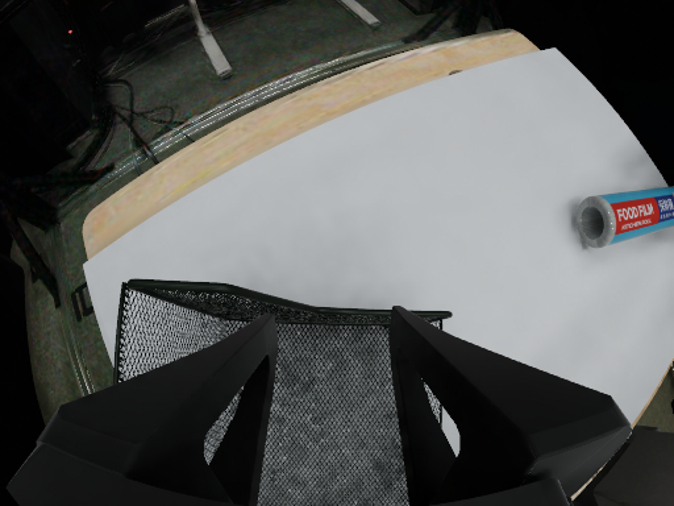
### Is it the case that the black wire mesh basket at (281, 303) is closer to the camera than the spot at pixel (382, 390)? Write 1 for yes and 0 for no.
1

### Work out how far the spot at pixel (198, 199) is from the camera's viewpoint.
Around 30.3 cm.

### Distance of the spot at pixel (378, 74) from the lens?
Around 39.1 cm.

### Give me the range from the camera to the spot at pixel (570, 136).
Around 34.0 cm.

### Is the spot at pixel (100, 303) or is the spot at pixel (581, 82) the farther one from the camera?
The spot at pixel (581, 82).

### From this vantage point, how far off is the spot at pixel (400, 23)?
Around 127.8 cm.

